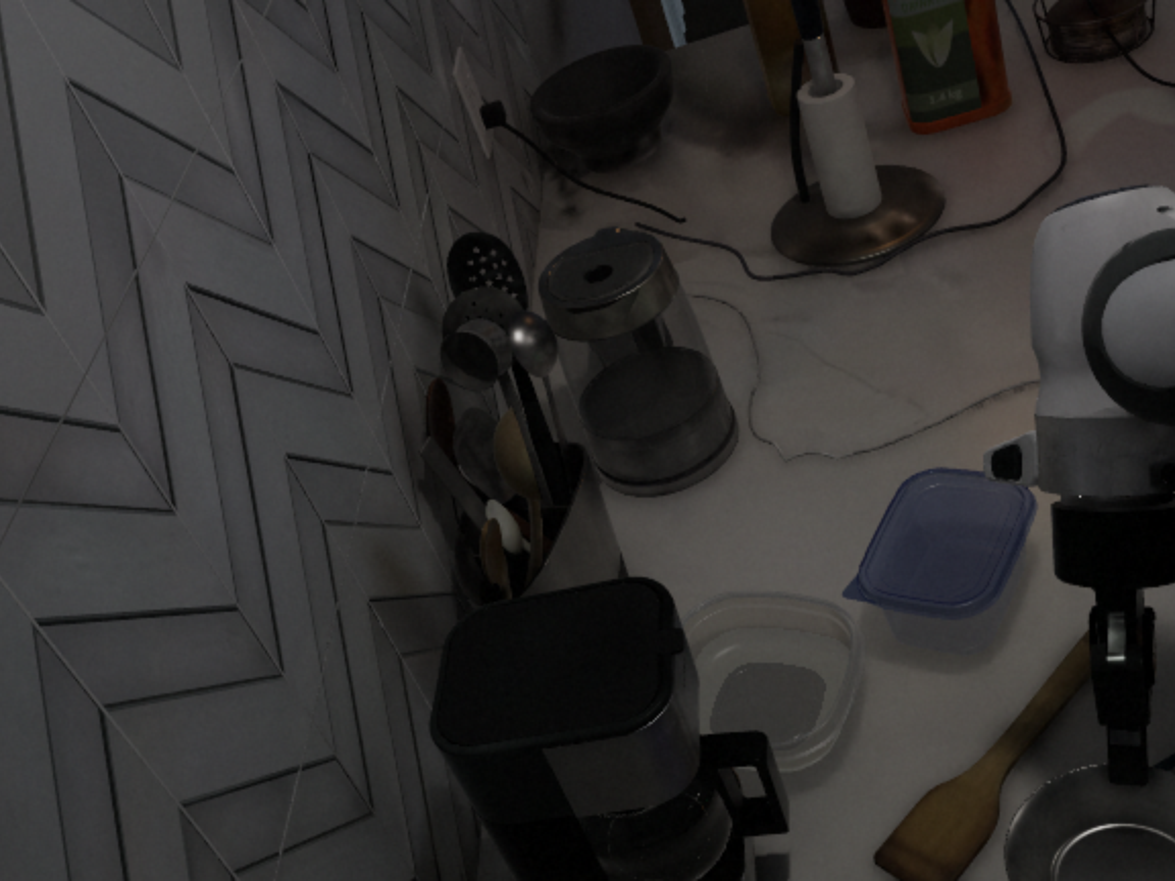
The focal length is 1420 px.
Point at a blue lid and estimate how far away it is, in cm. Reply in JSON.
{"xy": [957, 539], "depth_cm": 117.2}
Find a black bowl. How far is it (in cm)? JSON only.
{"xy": [629, 88], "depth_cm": 205.0}
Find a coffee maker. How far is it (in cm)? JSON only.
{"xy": [555, 682], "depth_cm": 95.1}
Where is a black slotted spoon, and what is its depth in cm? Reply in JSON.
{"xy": [517, 286], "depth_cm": 134.2}
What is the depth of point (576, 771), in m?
0.93
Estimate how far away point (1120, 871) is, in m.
0.85
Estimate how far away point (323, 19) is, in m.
1.30
